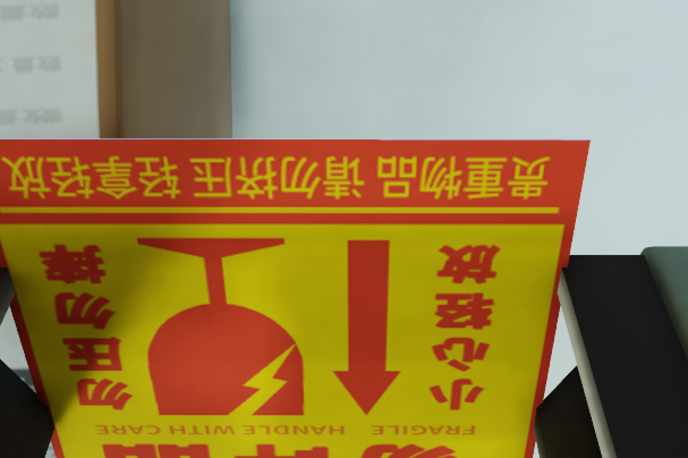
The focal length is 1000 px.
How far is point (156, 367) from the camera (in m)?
0.09
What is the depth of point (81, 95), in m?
0.13
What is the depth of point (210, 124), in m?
0.17
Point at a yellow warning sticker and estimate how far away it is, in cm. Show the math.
Pixel: (402, 375)
Endpoints: (15, 325), (556, 325)
Apparent size = 556 − 15 = 541 px
True size ≈ 4.9 cm
Depth = focal length × true size / apparent size = 1000 × 4.9 / 541 = 9.1 cm
